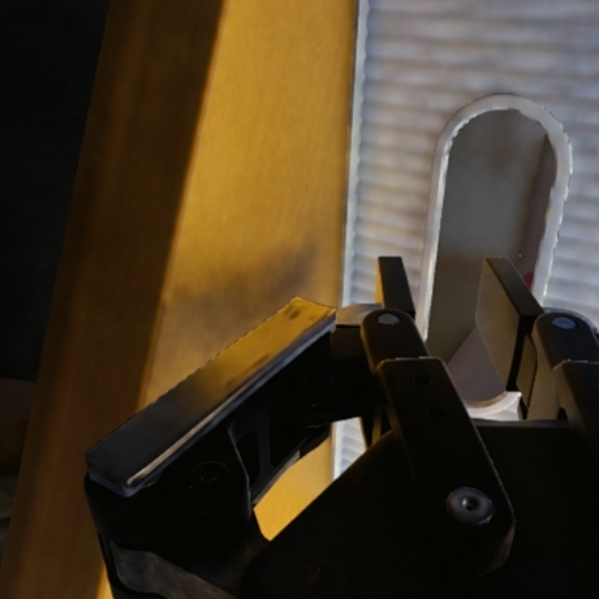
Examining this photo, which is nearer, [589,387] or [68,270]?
[589,387]

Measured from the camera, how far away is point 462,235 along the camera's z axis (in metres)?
0.346

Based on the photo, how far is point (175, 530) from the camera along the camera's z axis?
81 mm

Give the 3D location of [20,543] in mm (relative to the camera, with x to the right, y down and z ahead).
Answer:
(-74, 65, 156)

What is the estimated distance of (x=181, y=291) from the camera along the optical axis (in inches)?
5.46

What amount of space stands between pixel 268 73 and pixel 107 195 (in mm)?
50

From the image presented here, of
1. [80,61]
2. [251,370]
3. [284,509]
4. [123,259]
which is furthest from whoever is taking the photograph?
[80,61]

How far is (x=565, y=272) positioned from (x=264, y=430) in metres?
0.113

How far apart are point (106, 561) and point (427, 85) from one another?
0.495 feet

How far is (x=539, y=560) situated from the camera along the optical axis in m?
0.072

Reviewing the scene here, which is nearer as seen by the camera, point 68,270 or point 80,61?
point 68,270

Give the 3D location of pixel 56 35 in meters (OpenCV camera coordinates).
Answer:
(-0.361, -0.393, 0.890)

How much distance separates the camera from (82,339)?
0.481 feet

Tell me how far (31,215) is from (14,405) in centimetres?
30.3

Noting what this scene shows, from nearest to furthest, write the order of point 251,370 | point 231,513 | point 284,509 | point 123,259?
point 231,513 → point 251,370 → point 123,259 → point 284,509

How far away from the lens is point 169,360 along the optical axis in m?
0.141

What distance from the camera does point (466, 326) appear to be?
42.0 centimetres

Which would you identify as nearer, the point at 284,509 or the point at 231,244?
the point at 231,244

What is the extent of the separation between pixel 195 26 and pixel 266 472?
0.324 ft

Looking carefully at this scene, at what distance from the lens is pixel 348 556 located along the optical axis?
0.074 meters

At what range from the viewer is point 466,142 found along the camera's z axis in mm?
305

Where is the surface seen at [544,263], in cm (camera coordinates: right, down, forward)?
(7.5, -1.1, 17.2)
